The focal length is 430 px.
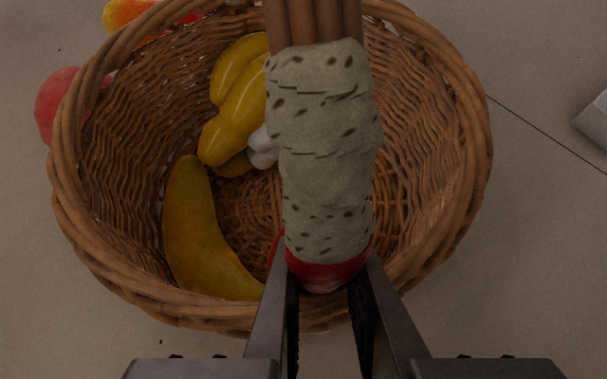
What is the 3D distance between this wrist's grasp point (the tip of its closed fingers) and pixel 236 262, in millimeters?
104

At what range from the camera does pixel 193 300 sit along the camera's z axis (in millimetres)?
168

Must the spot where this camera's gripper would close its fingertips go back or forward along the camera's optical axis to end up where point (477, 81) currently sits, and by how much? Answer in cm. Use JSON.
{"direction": "forward", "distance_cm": 5.2}

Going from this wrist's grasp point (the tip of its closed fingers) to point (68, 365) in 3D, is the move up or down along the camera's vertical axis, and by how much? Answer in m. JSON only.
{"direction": "down", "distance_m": 0.081}

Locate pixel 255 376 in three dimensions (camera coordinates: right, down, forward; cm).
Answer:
(-0.8, 3.1, 7.2)

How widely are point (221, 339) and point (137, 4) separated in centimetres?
24.0

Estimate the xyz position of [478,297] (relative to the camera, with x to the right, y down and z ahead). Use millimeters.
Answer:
(114, 71, 281)

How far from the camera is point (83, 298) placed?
28.3cm

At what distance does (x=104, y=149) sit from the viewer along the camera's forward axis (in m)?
0.234

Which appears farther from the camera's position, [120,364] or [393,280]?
[120,364]

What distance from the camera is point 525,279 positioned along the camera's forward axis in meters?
0.285

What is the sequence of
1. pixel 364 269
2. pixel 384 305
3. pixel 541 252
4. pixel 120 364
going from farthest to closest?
1. pixel 541 252
2. pixel 120 364
3. pixel 364 269
4. pixel 384 305

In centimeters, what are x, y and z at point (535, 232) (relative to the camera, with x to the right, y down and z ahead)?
(16.0, 3.0, 29.7)

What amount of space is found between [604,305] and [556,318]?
3.4cm

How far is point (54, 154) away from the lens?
19.1cm

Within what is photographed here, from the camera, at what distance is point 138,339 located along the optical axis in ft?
0.896

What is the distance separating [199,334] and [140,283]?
116 mm

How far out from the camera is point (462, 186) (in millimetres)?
187

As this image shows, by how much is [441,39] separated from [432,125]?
0.168 feet

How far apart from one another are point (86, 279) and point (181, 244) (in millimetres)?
86

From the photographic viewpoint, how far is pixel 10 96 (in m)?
0.341

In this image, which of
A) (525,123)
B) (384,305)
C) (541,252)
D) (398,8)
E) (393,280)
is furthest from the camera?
(525,123)

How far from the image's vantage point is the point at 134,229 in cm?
25.5

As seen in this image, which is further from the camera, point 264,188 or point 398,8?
point 264,188

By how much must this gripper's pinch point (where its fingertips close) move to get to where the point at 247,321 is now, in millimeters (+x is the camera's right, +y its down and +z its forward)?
(-29, 22, 12)

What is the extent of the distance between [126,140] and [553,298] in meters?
0.287
